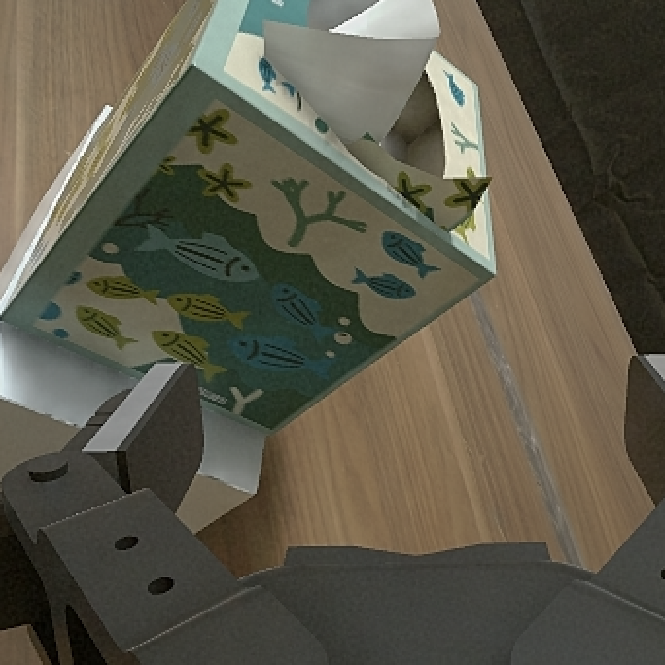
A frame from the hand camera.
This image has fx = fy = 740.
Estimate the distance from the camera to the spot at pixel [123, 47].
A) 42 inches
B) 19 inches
B)
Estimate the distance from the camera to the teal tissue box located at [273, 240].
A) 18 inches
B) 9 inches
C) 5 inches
B)
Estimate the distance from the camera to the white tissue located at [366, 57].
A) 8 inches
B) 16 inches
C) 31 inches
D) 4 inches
A)
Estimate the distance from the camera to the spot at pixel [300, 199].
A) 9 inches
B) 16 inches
A)
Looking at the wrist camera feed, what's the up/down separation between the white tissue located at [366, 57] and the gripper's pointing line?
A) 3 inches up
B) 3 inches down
A)
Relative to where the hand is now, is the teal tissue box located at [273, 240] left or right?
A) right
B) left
B)
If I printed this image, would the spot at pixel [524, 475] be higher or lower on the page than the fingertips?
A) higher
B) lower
B)
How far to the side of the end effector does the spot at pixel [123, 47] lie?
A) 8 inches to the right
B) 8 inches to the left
B)
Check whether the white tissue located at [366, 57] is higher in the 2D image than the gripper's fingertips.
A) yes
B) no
A)
